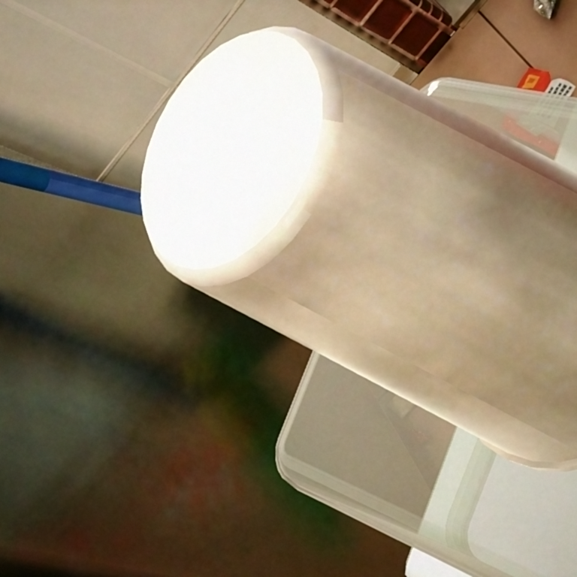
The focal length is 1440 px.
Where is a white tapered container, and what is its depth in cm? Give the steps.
Location: (382, 266)
Edges: (331, 359), (466, 115)
Span in pixels = √((466 - 331)² + (359 - 115)²) = 279 px
Actual span ≈ 7.0 cm
Depth = focal length · actual span / span in pixels = 1440 · 7.0 / 279 = 36.1 cm
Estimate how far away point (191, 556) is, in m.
1.125
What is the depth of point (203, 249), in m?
0.334
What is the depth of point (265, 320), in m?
0.352
